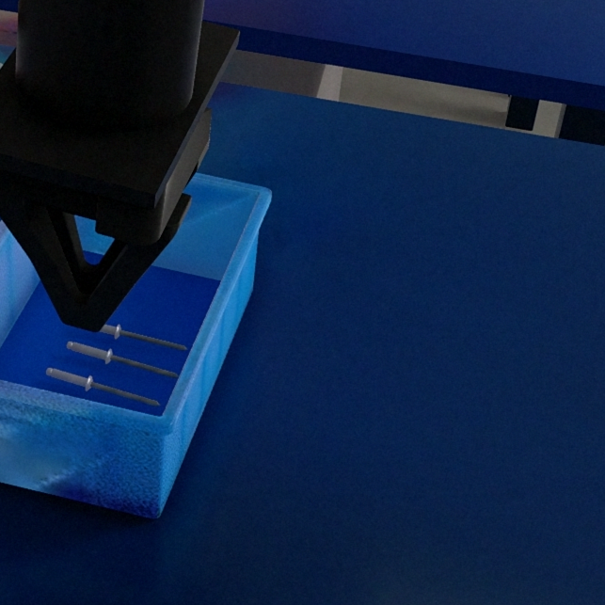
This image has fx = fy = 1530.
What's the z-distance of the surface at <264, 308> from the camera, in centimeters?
65

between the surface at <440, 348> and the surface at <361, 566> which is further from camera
surface at <440, 348>

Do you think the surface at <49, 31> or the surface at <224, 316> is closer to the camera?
surface at <49, 31>

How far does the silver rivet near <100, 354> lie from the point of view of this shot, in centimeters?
60

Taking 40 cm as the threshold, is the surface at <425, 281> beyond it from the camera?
Yes.

